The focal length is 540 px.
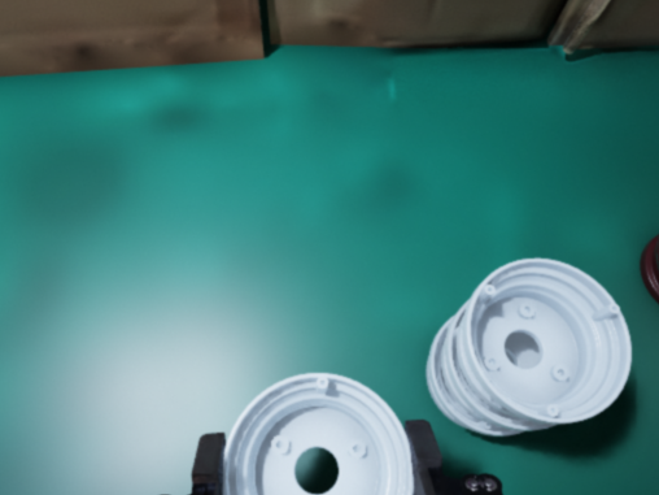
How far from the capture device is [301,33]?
33.9cm

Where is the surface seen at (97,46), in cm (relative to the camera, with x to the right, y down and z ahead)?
(-13.5, -11.7, 31.8)

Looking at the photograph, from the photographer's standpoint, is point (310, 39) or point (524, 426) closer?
point (524, 426)

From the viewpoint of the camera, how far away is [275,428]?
0.192 m

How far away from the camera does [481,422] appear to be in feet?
0.787

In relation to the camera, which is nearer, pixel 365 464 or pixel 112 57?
pixel 365 464

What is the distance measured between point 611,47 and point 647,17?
0.085ft

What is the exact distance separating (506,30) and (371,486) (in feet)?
0.922

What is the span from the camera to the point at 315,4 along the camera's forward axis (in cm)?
31.7

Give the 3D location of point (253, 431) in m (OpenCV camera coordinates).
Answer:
(-0.025, 0.061, 0.179)

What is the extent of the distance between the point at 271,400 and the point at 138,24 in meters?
0.235

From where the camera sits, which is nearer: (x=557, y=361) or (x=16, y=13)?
(x=557, y=361)

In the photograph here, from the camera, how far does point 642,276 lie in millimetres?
297

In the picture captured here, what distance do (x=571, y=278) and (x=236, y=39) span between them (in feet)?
0.767

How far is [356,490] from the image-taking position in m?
0.185

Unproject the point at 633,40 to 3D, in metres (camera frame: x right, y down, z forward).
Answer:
(0.195, -0.132, 0.349)

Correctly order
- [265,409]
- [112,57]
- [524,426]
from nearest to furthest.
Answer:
[265,409]
[524,426]
[112,57]

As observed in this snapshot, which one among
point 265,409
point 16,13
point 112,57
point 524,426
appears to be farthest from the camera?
point 112,57

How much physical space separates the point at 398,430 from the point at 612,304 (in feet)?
0.303

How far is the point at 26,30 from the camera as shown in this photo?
30.1 centimetres

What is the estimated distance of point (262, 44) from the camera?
0.333 metres

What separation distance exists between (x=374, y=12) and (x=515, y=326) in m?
0.206

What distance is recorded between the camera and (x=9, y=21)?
0.294 meters
